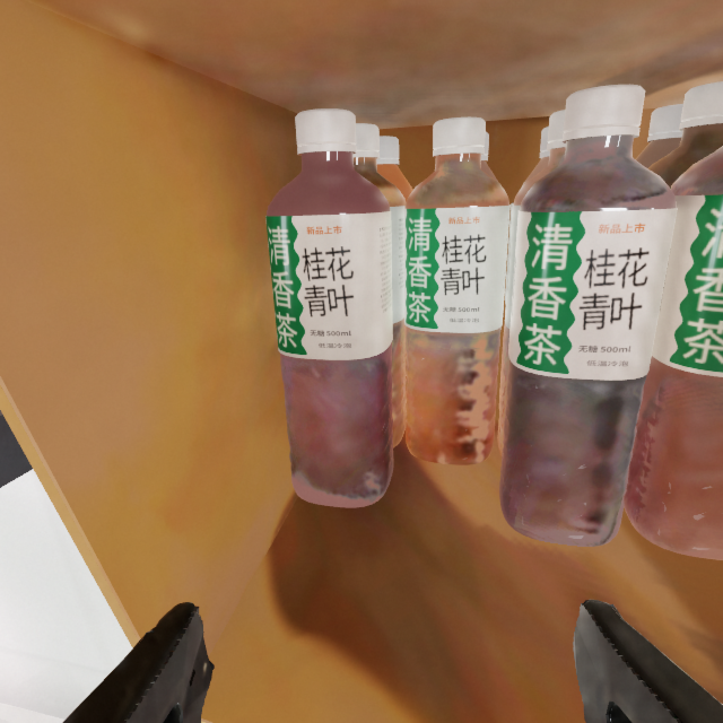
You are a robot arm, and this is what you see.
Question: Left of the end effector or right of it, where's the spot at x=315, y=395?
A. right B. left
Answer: B.

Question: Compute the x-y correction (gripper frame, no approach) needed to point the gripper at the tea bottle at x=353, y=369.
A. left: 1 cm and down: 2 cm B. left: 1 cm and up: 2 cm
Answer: A.

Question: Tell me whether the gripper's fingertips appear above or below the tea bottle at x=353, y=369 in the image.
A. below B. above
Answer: A.

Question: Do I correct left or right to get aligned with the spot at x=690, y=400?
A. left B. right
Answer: B.

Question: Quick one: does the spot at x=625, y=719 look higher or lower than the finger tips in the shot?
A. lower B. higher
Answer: A.

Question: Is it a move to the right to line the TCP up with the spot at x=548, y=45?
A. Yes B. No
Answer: A.

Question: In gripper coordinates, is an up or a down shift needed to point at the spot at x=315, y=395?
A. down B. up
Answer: A.

